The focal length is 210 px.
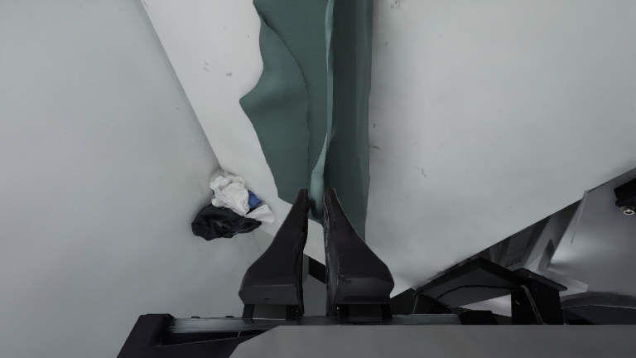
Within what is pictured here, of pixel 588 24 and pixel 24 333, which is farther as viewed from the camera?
pixel 24 333

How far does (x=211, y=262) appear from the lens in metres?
1.04

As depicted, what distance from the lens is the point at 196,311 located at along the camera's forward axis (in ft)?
3.60

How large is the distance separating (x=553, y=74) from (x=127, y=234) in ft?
2.96

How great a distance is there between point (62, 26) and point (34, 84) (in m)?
0.11

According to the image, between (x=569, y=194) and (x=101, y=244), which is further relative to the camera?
(x=101, y=244)

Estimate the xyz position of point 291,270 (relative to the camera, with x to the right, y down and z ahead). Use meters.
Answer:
(-0.011, 0.036, 0.084)

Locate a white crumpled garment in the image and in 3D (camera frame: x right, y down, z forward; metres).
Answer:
[226,189], at (-0.331, 0.037, 0.773)

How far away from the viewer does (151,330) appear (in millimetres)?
83

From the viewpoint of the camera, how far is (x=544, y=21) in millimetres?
195

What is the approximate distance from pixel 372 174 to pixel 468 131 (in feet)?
0.61

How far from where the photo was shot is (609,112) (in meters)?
0.21

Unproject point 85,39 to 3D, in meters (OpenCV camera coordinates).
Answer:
(-0.416, -0.250, 0.383)

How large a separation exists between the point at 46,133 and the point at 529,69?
28.69 inches

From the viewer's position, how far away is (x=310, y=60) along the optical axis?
0.33m

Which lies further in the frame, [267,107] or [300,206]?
[267,107]

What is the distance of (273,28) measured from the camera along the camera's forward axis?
308mm

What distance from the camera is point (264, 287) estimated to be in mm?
79

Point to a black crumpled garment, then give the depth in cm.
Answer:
(209, 224), 82.5 cm
